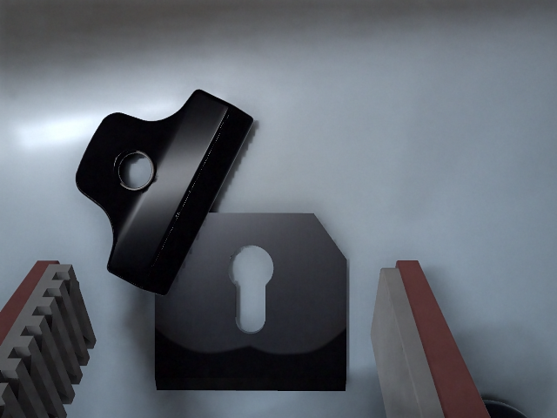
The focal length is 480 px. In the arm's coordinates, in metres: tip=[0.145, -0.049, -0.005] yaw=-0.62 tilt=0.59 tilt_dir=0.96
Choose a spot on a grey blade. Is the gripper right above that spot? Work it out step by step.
Grey blade: at (212, 361)
Spot straight below the gripper: (240, 283)
Error right in the image ≈ -0.006 m
Error up in the image ≈ -0.018 m
Image right, in the arm's axes = (cos(yaw), sin(yaw)) = (cos(-0.62), sin(-0.62)) = (0.814, -0.581)
Image up, in the arm's axes = (-sin(yaw), cos(yaw)) = (0.581, 0.814)
Move = error right * image right + error up * image up = -0.006 * (0.814, -0.581) + (-0.018) * (0.581, 0.814) = (-0.015, -0.011) m
Goal = tip + move = (0.145, -0.049) + (-0.015, -0.011) = (0.130, -0.060) m
Distance to move = sqrt((-0.015)^2 + (-0.011)^2) = 0.019 m
Lined up (within 0.02 m)? 0.019 < 0.02, so yes
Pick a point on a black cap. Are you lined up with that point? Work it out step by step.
Black cap: at (167, 205)
Spot straight below the gripper: (240, 283)
Error right in the image ≈ -0.014 m
Error up in the image ≈ 0.018 m
Image right, in the arm's axes = (cos(yaw), sin(yaw)) = (cos(-0.62), sin(-0.62)) = (0.814, -0.581)
Image up, in the arm's axes = (-sin(yaw), cos(yaw)) = (0.581, 0.814)
Move = error right * image right + error up * image up = -0.014 * (0.814, -0.581) + 0.018 * (0.581, 0.814) = (-0.001, 0.023) m
Goal = tip + move = (0.145, -0.049) + (-0.001, 0.023) = (0.144, -0.026) m
Distance to move = sqrt((-0.001)^2 + 0.023^2) = 0.023 m
Lined up (within 0.02 m)? 0.023 >= 0.02, so no
